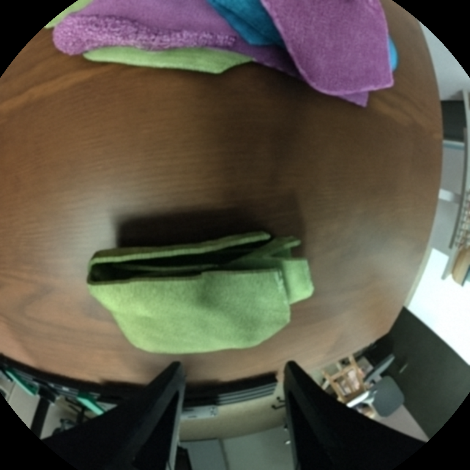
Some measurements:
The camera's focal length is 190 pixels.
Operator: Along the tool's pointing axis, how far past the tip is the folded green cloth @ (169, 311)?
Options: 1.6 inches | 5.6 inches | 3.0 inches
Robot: 1.6 inches
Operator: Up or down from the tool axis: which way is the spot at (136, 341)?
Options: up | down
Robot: down
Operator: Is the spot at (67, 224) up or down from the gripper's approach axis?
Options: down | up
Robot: up
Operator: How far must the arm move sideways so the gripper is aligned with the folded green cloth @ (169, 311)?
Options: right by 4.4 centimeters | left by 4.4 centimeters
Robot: left by 4.4 centimeters
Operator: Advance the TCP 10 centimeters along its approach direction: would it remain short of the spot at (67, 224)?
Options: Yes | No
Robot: No
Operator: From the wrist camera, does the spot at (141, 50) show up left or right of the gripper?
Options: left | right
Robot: left
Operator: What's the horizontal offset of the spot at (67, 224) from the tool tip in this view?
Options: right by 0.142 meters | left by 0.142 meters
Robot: left by 0.142 meters
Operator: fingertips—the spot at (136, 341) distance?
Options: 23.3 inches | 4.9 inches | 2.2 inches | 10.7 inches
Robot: 4.9 inches
